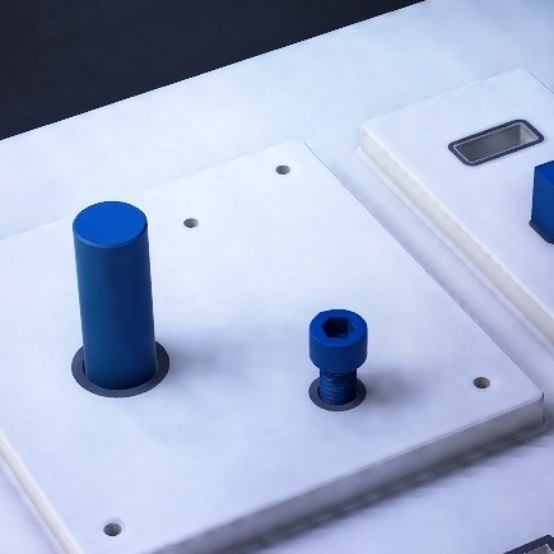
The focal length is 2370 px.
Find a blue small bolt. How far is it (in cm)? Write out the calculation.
Position in the image: (340, 340)
Edges: (338, 309), (338, 404)
Size in pixels = 404 - 309 = 95 px
Actual size ~ 2.2 cm
Distance from the camera = focal length * actual size / size in pixels = 2370 * 2.2 / 95 = 54.9 cm
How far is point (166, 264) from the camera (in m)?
0.558
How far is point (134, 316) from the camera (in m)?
0.514
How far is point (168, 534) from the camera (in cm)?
49.0
